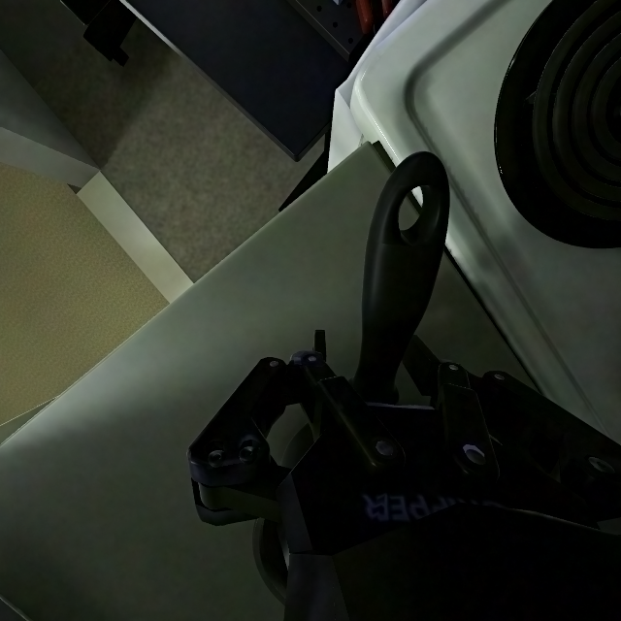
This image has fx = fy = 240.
Q1. What left/right and up/down correction puts the surface at <422, 96> dead ahead of the jaws?
A1. Right: 4.3 centimeters / up: 16.5 centimeters.

Q2. How far in the gripper's pointing direction does the surface at <449, 50> lie beyond the fingertips?
A2. 7.2 centimeters.

Q3. For alignment with the surface at <406, 40>, is a rightward move of the end effector required? (Y/N)
A3. Y.

Q4. which direction should the robot hand go, and how much, to face the surface at <449, 50> straight on
A4. Right: 5.9 centimeters / up: 19.2 centimeters.

Q5. How far forward of the tool tip is the surface at <422, 96>, along the tool axis?
A5. 6.8 centimeters.

Q6. From what the wrist cam shows, up or down to be dead-on the surface at <406, 40>?
A6. Up.

Q7. From the fingertips, how far forward (along the gripper axis) is the surface at <406, 40>?
A7. 6.7 centimeters.

